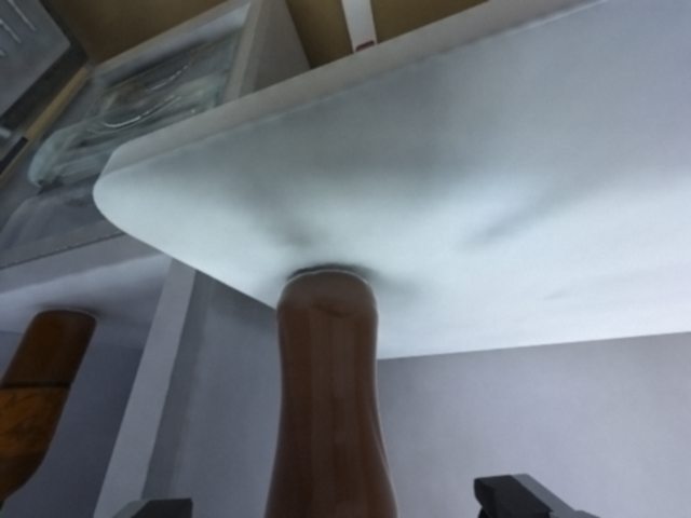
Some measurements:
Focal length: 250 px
* **lateral correction for pixel <26, 253>:** left
* **pixel <146, 428> left-right offset from the jaws (cm; count right as positive):** -12
* **gripper advance to level with the dark brown drink bottle near <346, 468> (cm):** 4
* **gripper advance to level with pixel <26, 253> (cm):** 21
* **forward end effector travel left to pixel <146, 428> (cm):** 9
